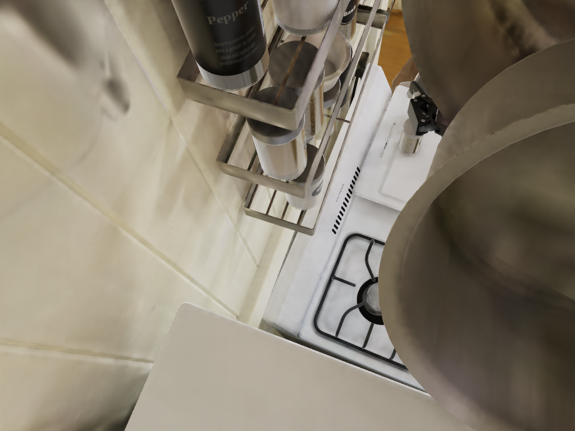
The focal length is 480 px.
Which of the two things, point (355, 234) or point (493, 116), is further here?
point (355, 234)

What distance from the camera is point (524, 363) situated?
8.85 inches

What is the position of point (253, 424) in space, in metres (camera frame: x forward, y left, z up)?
(0.271, 0.019, -0.117)

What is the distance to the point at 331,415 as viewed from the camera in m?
0.268

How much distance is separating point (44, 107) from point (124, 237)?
12.3 centimetres

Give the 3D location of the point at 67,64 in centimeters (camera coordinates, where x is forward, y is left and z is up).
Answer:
(22.1, 10.0, 6.9)

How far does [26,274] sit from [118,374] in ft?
0.561

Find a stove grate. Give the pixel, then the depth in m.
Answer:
[397, 364], 0.955 m

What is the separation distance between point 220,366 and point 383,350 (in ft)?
2.530

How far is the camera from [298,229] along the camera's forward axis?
56.0cm

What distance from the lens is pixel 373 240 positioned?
1021mm

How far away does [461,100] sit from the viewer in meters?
0.224

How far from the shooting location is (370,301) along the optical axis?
3.310 feet

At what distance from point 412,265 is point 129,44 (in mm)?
191

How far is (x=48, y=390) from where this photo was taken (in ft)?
0.952

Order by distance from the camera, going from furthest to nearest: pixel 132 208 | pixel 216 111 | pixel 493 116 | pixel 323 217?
pixel 323 217
pixel 216 111
pixel 132 208
pixel 493 116

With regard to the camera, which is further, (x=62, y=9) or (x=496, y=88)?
(x=62, y=9)

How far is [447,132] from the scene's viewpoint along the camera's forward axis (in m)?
0.208
